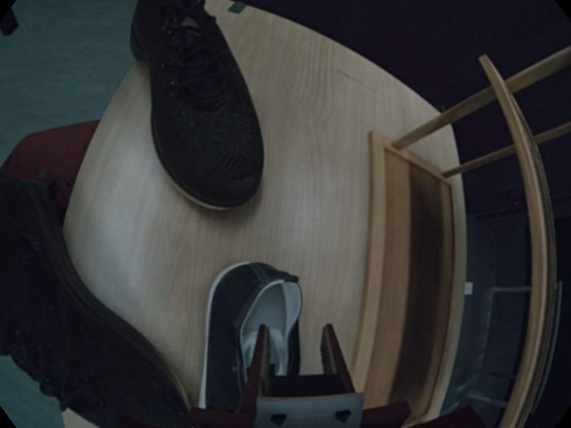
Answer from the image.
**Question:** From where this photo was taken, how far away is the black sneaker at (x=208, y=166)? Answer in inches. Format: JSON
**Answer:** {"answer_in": 6}

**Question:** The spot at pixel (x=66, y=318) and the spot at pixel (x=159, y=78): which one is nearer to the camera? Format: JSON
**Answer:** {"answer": "spot at pixel (x=66, y=318)"}

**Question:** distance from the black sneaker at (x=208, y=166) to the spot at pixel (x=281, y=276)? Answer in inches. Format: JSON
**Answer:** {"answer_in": 3}

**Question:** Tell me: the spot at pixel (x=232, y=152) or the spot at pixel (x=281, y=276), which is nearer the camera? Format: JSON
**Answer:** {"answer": "spot at pixel (x=281, y=276)"}

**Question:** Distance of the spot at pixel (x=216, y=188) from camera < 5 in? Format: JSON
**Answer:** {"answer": false}

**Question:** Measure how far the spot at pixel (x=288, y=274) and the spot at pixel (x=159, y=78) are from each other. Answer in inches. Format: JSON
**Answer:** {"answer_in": 7}

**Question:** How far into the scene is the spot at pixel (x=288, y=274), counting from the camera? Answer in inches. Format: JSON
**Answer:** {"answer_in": 6}

